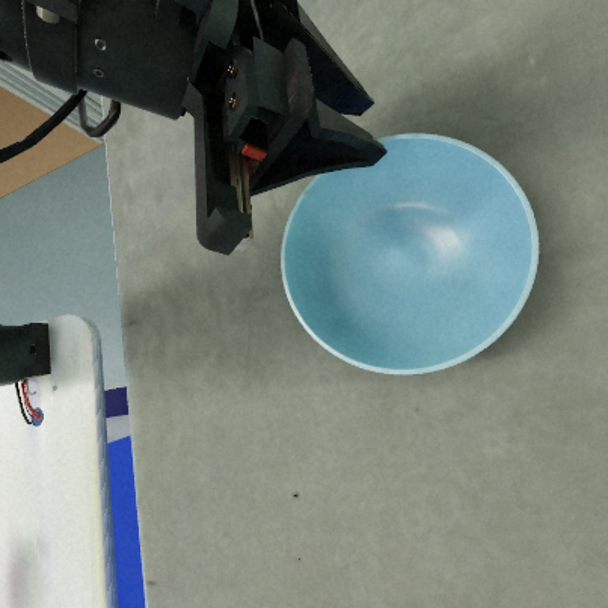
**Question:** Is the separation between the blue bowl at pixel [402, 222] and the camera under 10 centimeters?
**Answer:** No.

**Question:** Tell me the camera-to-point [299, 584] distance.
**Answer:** ~24.3 centimeters.

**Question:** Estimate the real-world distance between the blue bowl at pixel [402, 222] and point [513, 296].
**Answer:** ~8.9 centimeters.

